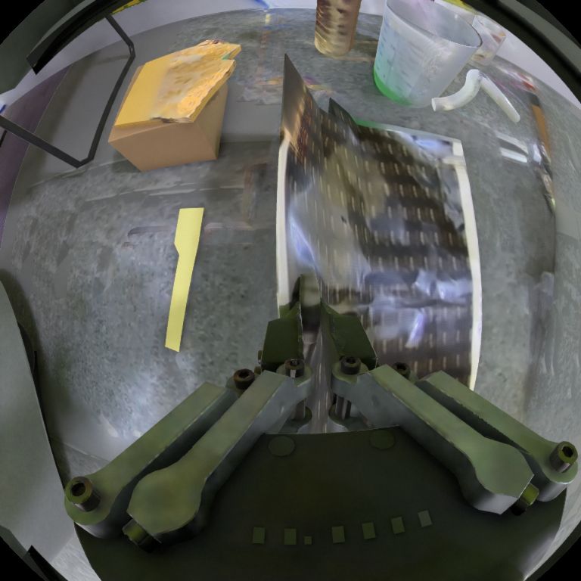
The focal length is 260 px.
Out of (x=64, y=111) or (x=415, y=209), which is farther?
(x=64, y=111)

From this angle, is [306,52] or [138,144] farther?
[306,52]

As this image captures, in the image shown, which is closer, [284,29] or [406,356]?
[406,356]

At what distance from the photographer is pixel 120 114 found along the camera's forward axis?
0.201 meters

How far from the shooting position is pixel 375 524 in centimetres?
2.7

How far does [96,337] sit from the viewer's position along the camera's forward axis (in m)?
0.279

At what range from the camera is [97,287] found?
0.927 ft

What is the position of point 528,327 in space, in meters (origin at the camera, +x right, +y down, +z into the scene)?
(0.338, 0.052, 0.261)

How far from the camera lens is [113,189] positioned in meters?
0.290

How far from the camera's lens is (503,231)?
0.270 metres

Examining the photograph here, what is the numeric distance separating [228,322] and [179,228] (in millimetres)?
122

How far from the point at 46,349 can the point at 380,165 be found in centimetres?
54.9

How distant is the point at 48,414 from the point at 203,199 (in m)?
0.449

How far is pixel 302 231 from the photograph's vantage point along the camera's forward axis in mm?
150

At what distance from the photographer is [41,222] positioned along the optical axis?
294 millimetres

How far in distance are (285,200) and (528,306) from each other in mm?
371

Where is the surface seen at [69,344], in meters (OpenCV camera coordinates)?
(-0.321, 0.079, 0.280)
